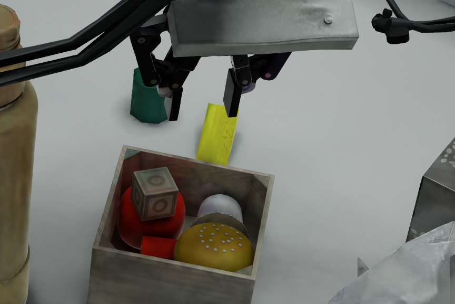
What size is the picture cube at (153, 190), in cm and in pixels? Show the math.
Actual size ≈ 4.0 cm
Edge pixels: (150, 169), (158, 218)
Size in pixels = √((158 − 150)² + (218 − 169)²) = 50 px
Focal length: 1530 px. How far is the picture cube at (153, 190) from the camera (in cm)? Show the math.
Depth = focal length × actual size / size in pixels = 1530 × 4.0 / 50 = 122.4 cm
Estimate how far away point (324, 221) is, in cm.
133.0
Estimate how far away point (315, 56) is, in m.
1.52
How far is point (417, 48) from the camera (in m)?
1.55
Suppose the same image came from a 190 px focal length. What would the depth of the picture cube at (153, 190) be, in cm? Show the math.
Depth = focal length × actual size / size in pixels = 190 × 4.0 / 50 = 15.2 cm
